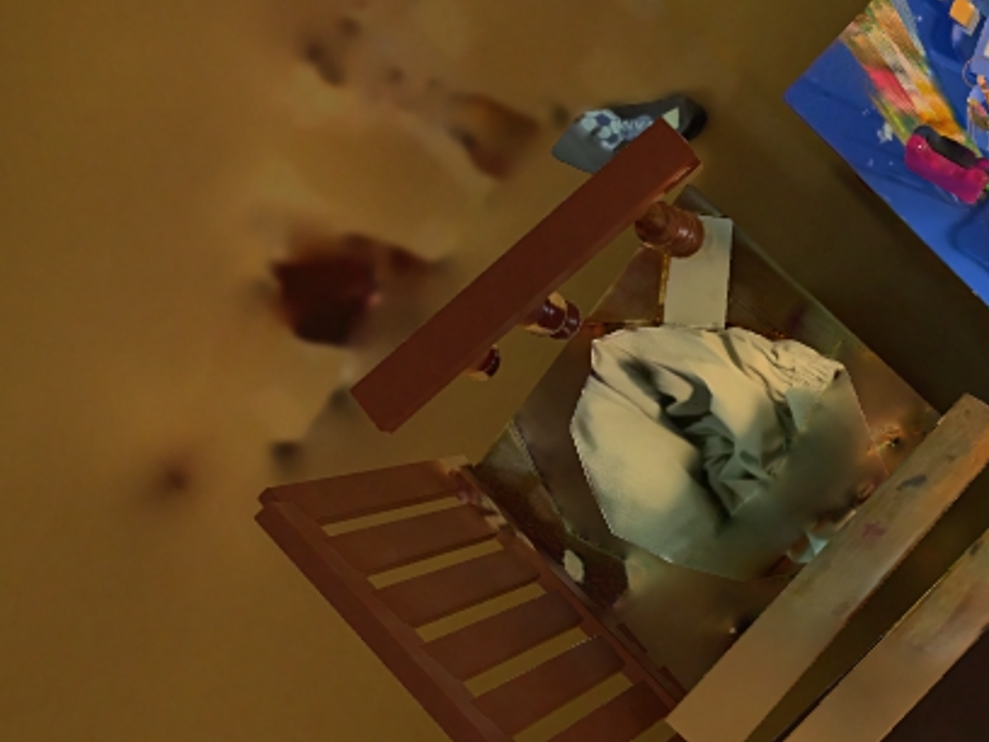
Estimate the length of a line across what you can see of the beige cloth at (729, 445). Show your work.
Physical size ≈ 35.4 cm
Opposite edges: (697, 569), (759, 334)
Size in pixels = √((759 - 697)² + (569 - 334)²) = 243 px
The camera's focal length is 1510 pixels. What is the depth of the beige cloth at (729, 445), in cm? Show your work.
Distance = focal length × physical size / size in pixels = 1510 × 35.4 / 243 = 220.0 cm
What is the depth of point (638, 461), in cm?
216.3
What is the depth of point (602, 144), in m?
2.631
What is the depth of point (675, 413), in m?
2.167
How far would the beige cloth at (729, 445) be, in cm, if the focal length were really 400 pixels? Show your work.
Distance = focal length × physical size / size in pixels = 400 × 35.4 / 243 = 58.3 cm
